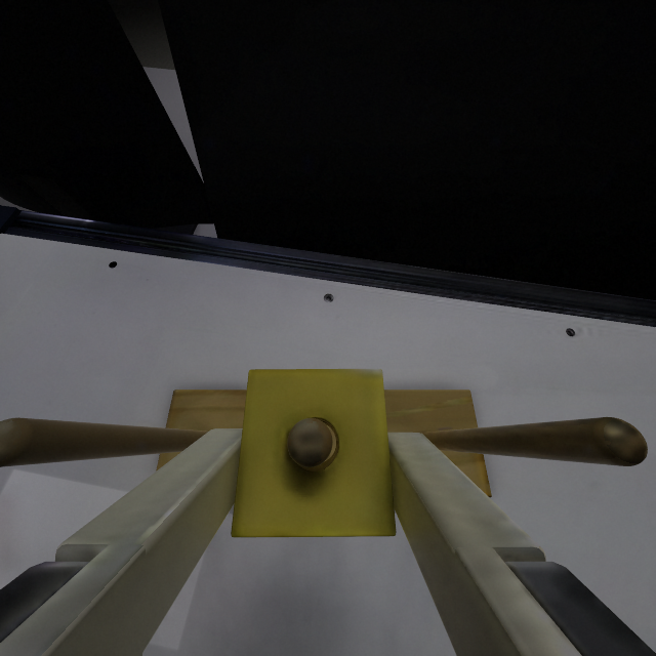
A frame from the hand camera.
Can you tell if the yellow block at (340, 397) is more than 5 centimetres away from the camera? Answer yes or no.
yes
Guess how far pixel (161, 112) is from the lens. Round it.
It's roughly 34 centimetres from the lens.
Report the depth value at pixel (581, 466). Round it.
It's about 24 centimetres away.
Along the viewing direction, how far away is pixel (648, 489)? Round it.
I'd say 23 centimetres.
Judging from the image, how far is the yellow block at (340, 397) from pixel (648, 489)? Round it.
My estimate is 33 centimetres.
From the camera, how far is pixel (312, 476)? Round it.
Estimated at 8 centimetres.
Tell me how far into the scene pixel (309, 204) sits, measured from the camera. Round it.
The camera is 42 centimetres from pixel (309, 204).
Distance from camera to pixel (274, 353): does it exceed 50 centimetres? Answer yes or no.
no
